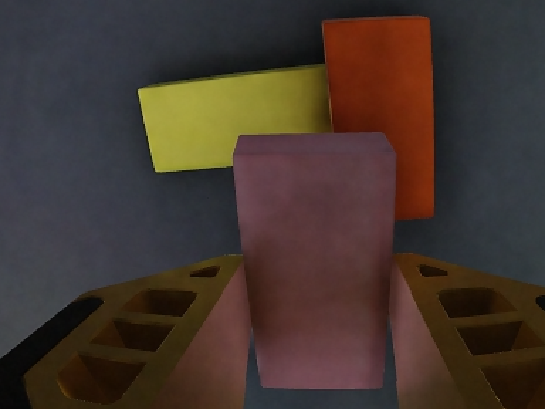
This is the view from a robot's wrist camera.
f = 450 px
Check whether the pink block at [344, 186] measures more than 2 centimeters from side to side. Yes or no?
Yes.
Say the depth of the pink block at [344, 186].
8 centimeters.
